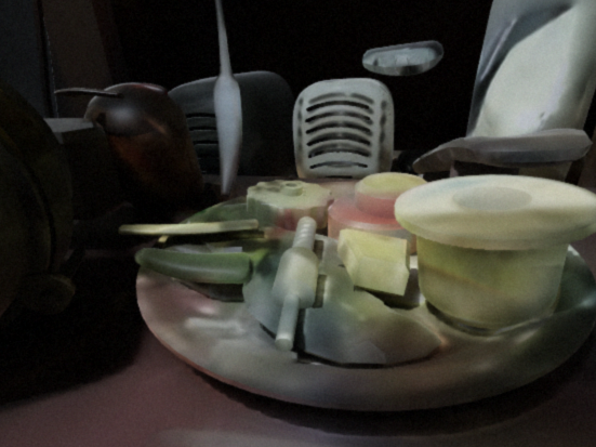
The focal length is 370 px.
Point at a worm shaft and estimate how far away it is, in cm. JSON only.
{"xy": [299, 285], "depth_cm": 11.6}
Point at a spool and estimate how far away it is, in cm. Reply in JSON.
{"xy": [507, 233], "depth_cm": 9.8}
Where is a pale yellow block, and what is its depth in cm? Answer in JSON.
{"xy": [371, 260], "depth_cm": 13.0}
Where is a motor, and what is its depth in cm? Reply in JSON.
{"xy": [26, 210], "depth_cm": 10.4}
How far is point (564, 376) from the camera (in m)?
0.112
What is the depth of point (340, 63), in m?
0.570
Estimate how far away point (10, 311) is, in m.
0.117
